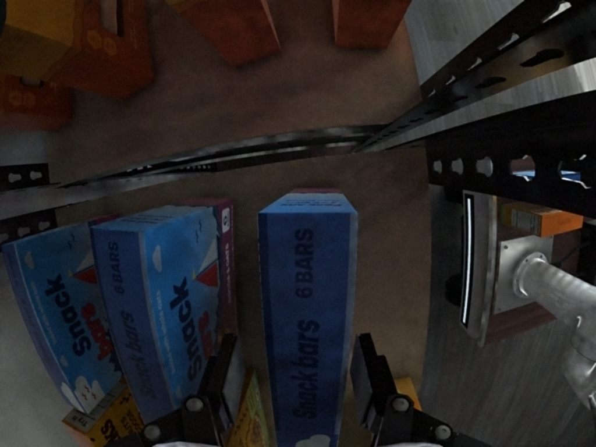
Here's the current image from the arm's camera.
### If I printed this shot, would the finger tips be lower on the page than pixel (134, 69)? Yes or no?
Yes.

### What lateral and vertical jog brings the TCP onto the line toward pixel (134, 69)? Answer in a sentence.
Getting the TCP in line with pixel (134, 69) takes 15 cm left and 18 cm up.

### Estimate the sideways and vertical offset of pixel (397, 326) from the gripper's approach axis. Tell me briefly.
Move the gripper 10 cm right and 7 cm down.

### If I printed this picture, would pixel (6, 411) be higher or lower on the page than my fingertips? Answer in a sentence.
In the picture, pixel (6, 411) appears lower than the fingertips.

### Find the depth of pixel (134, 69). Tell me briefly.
Looking through the camera, pixel (134, 69) is about 19 cm away.

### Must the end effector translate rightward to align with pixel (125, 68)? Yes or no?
No.

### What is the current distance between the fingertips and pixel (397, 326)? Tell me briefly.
The separation between the fingertips and pixel (397, 326) measures 16 cm.

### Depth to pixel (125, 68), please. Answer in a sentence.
Seen from the camera, pixel (125, 68) lies at a depth of 18 cm.

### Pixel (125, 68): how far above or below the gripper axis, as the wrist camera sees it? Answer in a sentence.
Viewed through the wrist-mounted camera, pixel (125, 68) is displaced vertically from the gripper's boresight by 18 cm up.

